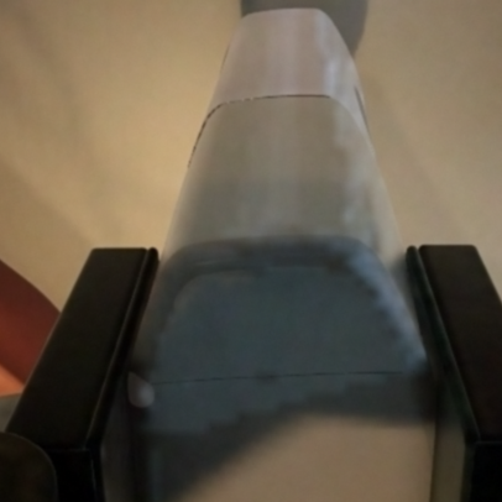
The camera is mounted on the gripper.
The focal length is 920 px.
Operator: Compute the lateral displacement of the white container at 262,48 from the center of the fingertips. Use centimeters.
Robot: 0.3 cm left
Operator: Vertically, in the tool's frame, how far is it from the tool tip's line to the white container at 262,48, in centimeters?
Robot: 2.1 cm up
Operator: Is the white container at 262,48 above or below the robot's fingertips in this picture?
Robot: above
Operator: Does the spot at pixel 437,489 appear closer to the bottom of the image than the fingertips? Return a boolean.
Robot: true
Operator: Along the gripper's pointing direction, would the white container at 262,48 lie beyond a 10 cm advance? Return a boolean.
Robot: false
